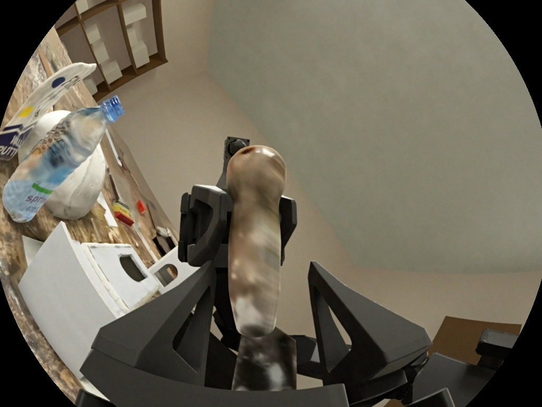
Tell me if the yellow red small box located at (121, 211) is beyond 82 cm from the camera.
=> No
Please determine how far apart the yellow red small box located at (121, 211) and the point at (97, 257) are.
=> About 48.2 cm, straight-line.
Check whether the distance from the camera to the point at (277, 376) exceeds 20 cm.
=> No
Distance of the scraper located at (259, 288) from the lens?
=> Depth: 8.6 cm.
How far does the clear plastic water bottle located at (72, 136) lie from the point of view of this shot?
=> Close to 12.5 cm.
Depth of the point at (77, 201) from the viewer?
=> The camera is 23.0 cm from the point at (77, 201).
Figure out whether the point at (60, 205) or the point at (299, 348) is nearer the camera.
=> The point at (60, 205), I think.
